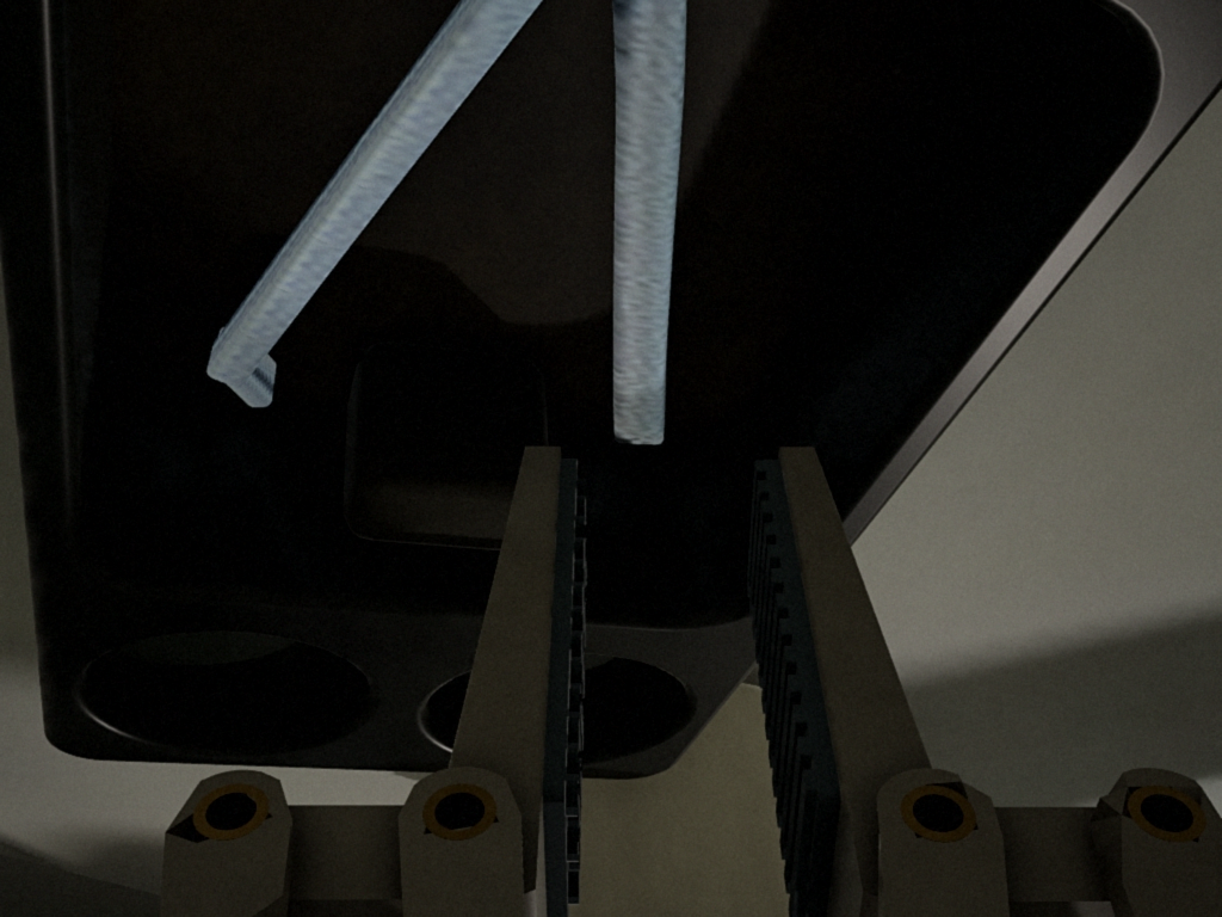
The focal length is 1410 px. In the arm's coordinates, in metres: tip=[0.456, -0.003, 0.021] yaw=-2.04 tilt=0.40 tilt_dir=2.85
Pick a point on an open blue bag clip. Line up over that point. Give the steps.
Open blue bag clip: at (363, 171)
Where the gripper would land: (616, 77)
Offset right in the image ~ -0.040 m
Offset up in the image ~ -0.014 m
Image right, in the arm's axes = (cos(yaw), sin(yaw)) = (cos(-2.04), sin(-2.04)) = (-0.452, -0.892)
Image up, in the arm's axes = (-sin(yaw), cos(yaw)) = (0.892, -0.452)
Move = offset right * image right + offset up * image up = -0.040 * (-0.452, -0.892) + (-0.014) * (0.892, -0.452) = (0.006, 0.042) m
New position = tip + move = (0.456, -0.003) + (0.006, 0.042) = (0.462, 0.039) m
Length of the move = sqrt(0.006**2 + 0.042**2) = 0.042 m
Lined up already (within 0.02 m)? 0.042 >= 0.02, so no
